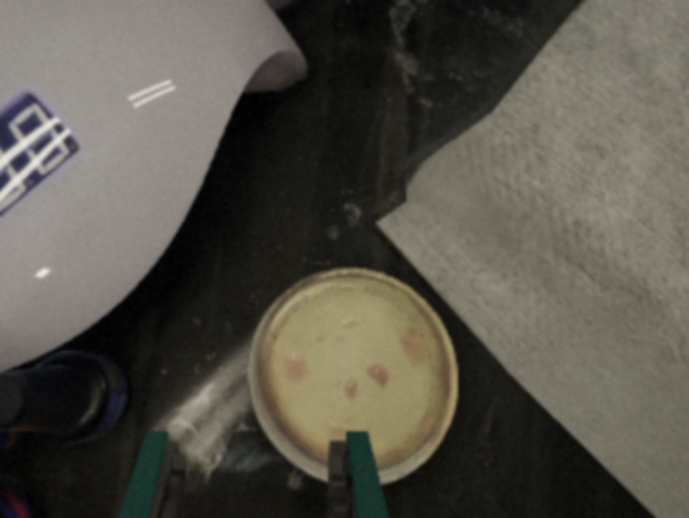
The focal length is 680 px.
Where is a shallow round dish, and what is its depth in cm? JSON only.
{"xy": [362, 329], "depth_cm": 21.5}
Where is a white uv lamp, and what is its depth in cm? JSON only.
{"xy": [11, 143], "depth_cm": 15.1}
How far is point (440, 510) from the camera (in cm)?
20.7
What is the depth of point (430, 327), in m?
0.21
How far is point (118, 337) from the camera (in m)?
0.22
